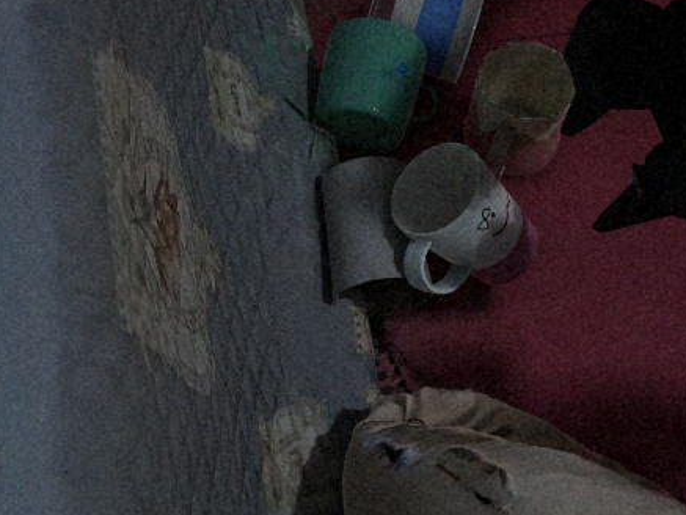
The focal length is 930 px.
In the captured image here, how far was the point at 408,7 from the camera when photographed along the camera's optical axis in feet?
2.66

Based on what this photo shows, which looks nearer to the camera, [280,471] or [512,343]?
[280,471]

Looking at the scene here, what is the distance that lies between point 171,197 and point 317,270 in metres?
0.20

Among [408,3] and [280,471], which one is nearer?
[280,471]

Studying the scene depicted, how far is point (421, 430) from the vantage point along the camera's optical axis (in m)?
0.60

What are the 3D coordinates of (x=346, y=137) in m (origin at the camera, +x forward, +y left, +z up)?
(0.812, -0.003, 0.105)

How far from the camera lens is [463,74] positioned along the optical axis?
887 mm

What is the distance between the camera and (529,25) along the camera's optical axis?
0.90 metres

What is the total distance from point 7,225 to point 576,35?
360 millimetres

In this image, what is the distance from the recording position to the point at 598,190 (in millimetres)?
821

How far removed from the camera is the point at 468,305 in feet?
2.53

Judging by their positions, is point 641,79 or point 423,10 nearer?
point 641,79

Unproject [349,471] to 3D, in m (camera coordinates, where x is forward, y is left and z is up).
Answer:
(0.612, -0.004, -0.139)

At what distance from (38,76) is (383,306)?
406 mm

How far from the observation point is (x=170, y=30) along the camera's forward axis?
638 mm

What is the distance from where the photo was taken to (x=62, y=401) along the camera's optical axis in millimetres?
378

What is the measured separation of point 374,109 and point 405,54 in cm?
6.1

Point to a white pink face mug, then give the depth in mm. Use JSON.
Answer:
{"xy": [423, 197], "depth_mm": 740}
